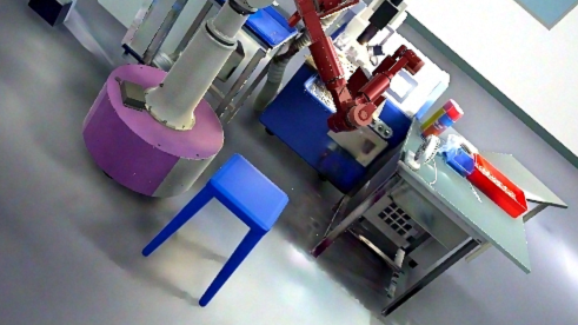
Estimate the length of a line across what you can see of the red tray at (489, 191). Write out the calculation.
Actual size ≈ 31.2 cm
Opposite edges: (475, 169), (526, 211)
Size in the image = √((526 − 475)² + (211 − 169)²) = 66 px
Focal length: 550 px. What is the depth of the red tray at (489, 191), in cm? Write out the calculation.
Distance = focal length × actual size ÷ size in the image = 550 × 31.2 ÷ 66 = 260.0 cm
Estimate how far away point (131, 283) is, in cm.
205.5
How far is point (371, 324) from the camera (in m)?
2.706
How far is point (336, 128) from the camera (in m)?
1.738
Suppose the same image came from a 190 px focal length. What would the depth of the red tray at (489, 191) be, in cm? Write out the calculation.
Distance = focal length × actual size ÷ size in the image = 190 × 31.2 ÷ 66 = 89.8 cm
